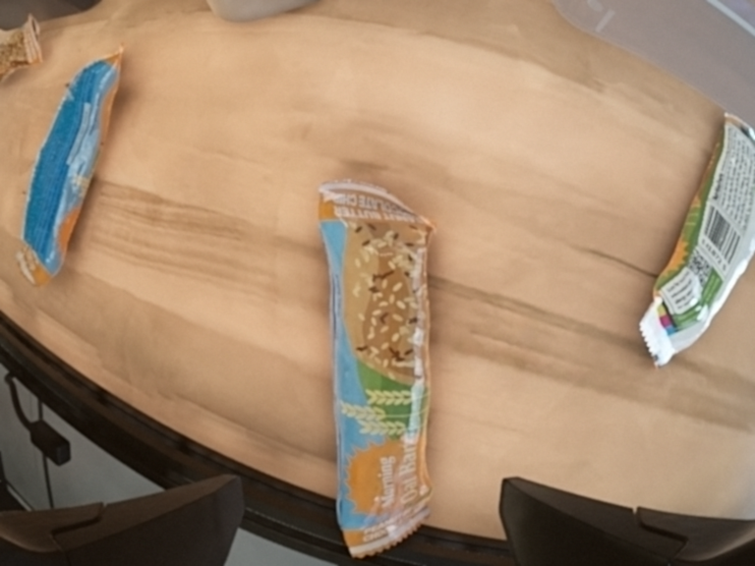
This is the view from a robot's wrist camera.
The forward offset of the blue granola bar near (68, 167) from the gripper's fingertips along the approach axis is 0.05 m.
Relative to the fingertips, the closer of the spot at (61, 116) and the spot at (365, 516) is the spot at (365, 516).
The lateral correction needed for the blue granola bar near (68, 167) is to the left.
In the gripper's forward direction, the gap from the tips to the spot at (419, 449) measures 0.04 m.
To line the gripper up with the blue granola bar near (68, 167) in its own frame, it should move 0.14 m to the left and 0.11 m up.
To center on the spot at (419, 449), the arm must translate right.
